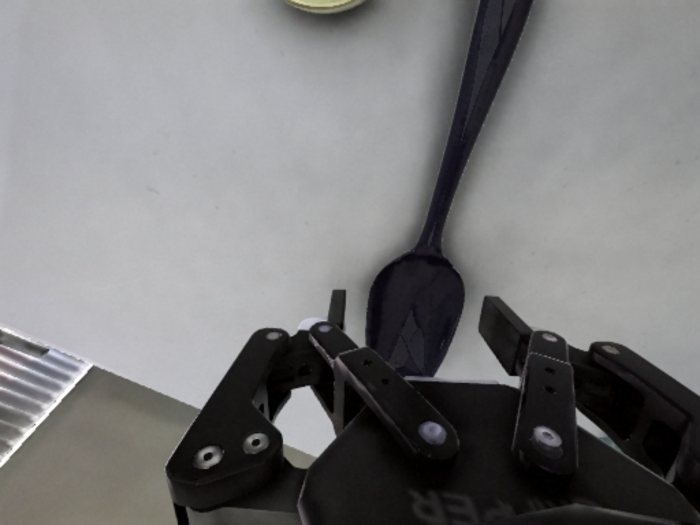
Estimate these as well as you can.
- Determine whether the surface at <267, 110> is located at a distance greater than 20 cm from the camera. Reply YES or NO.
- NO
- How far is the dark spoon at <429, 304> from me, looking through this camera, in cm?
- Around 18.5 cm.
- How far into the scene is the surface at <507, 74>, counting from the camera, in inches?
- That's 4.8 in.
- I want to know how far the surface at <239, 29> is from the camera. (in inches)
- 4.7 in or so.
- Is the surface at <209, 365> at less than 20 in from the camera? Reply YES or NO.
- YES
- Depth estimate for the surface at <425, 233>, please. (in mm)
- Its depth is about 154 mm.
